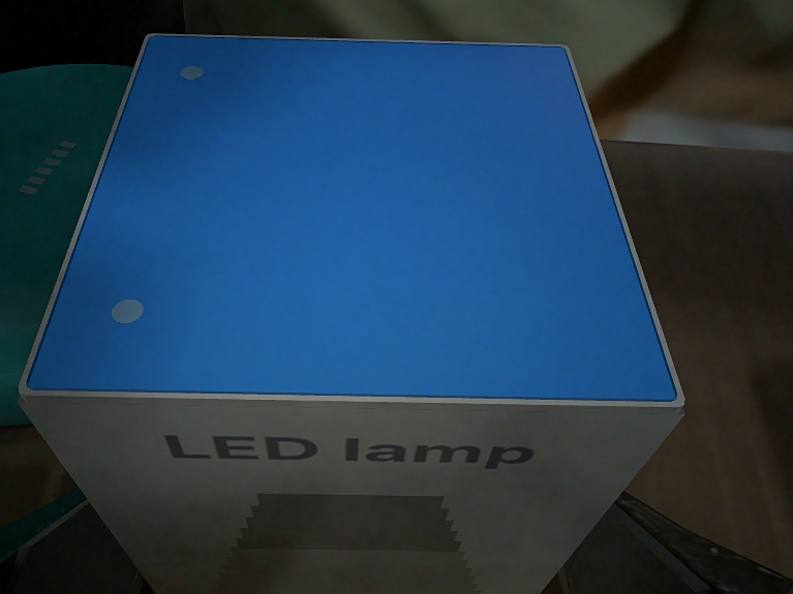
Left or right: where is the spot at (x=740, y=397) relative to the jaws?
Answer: right
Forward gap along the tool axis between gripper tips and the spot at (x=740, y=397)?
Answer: approx. 1.4 inches
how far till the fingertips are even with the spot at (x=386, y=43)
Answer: approx. 1.1 inches
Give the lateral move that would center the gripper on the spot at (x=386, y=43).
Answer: right by 0.2 inches
